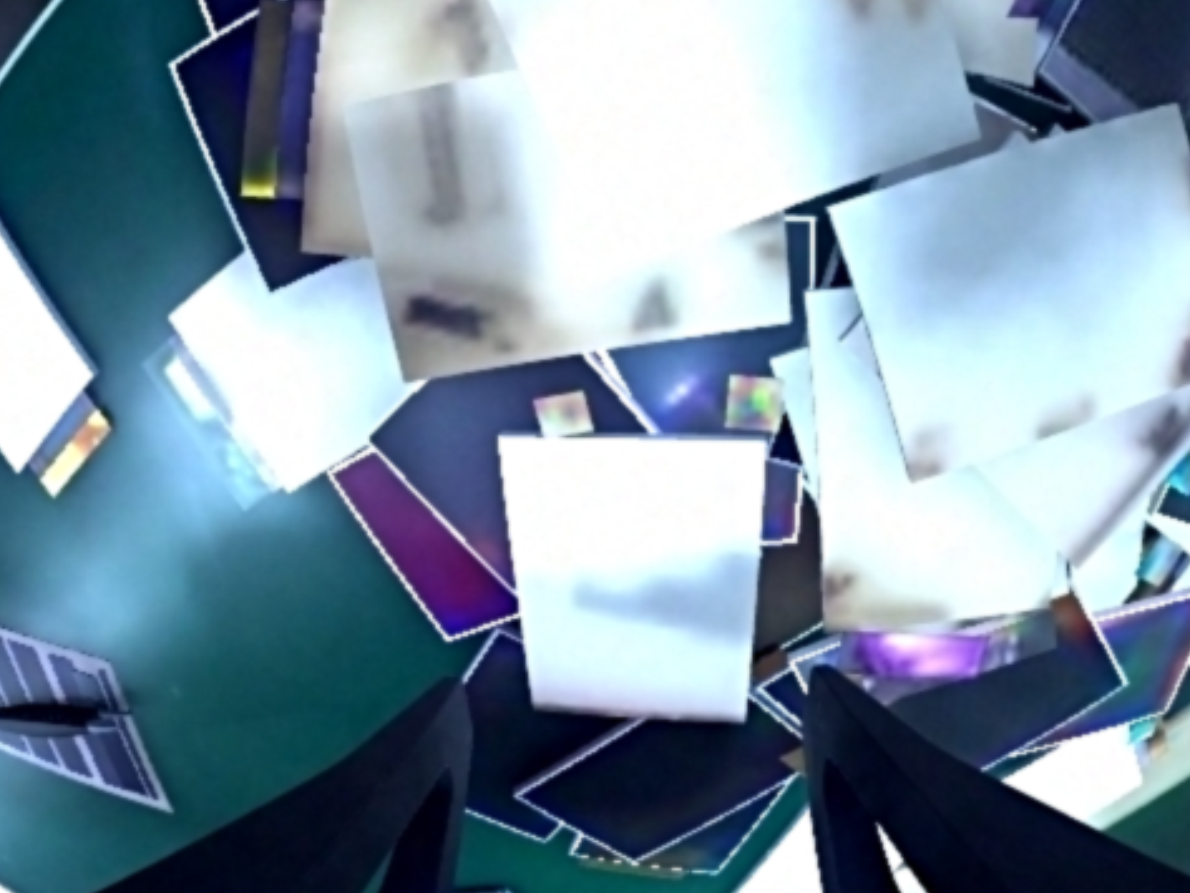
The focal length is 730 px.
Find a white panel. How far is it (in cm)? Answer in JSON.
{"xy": [620, 534], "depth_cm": 12.6}
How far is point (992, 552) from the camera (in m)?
0.116
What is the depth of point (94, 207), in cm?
11.8
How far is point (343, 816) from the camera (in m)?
0.064
